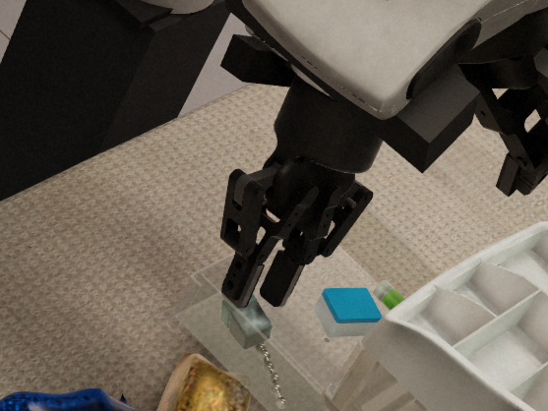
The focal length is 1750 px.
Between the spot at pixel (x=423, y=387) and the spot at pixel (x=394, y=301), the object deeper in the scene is the spot at pixel (x=394, y=301).
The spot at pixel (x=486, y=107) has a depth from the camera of 0.7 m.
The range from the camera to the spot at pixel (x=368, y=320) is 1.3 m.
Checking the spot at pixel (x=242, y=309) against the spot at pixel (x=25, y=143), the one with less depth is the spot at pixel (x=242, y=309).
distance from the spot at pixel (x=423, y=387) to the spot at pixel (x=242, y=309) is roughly 0.2 m
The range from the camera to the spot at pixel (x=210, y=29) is 1.7 m.
